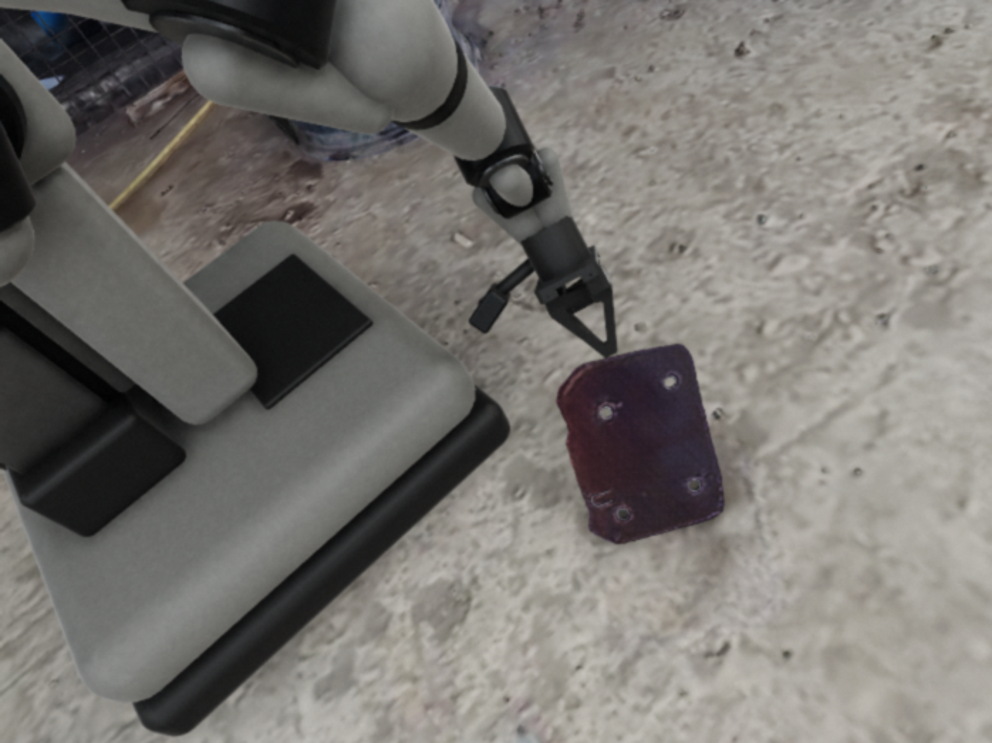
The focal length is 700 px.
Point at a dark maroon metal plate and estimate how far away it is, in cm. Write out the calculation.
Pixel: (608, 465)
Edges: (617, 355), (662, 534)
Size in pixels = √((662 − 617)² + (534 − 355)²) = 185 px
True size ≈ 20.6 cm
Depth = focal length × true size / size in pixels = 700 × 20.6 / 185 = 77.9 cm
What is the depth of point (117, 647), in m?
0.643
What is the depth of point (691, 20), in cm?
134.5
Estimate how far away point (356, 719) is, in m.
0.752
